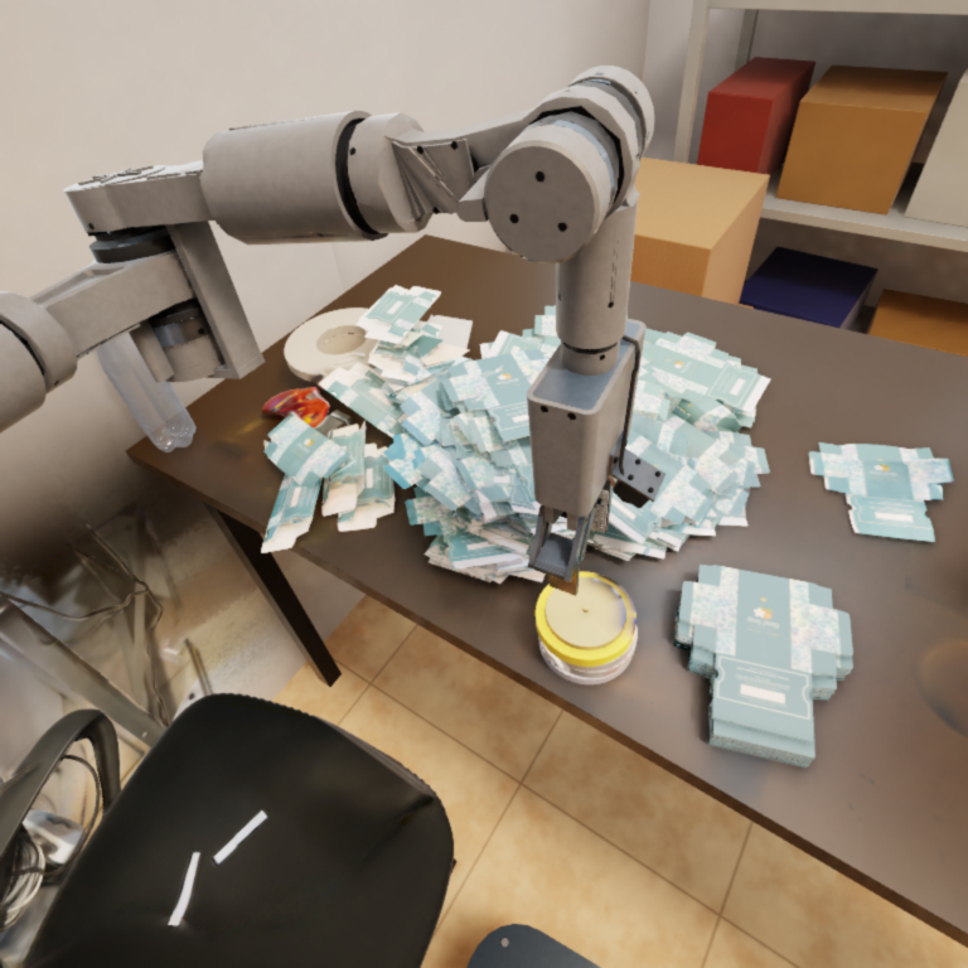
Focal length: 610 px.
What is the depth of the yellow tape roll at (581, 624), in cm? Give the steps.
Actual size ≈ 9.4 cm
Edge pixels: (535, 619), (636, 619)
Size in pixels = 636 − 535 = 101 px
Distance = focal length × actual size ÷ size in pixels = 610 × 9.4 ÷ 101 = 56.8 cm
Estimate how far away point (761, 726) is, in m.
0.519
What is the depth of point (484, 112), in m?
1.302
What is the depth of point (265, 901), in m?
0.774
